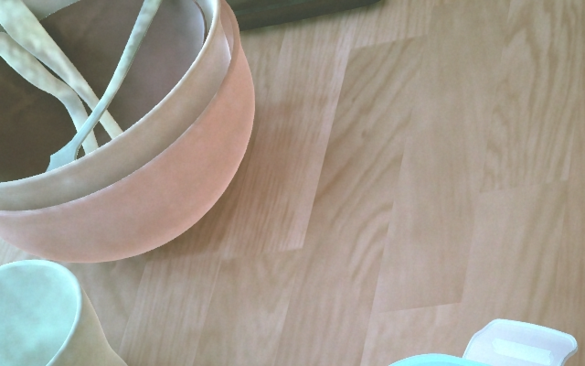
- From the camera, how far is the pink bowl at (127, 208)? A rough figure will do.
- 1.03 m
- what depth is pixel (371, 162) at
A rough figure will do.
- 1.10 m
- How far apart, point to point, are pixel (323, 133) and the pink bowl at (127, 208)? A rough figure will do.
- 0.15 m
- I'd like to know the distance between the cream-white spoon at (26, 34) and the light blue utensil at (72, 149). A rough figure will do.
- 0.09 m
- Report the point-to-point distance between pixel (181, 261) and pixel (371, 162). A rough figure will do.
- 0.12 m
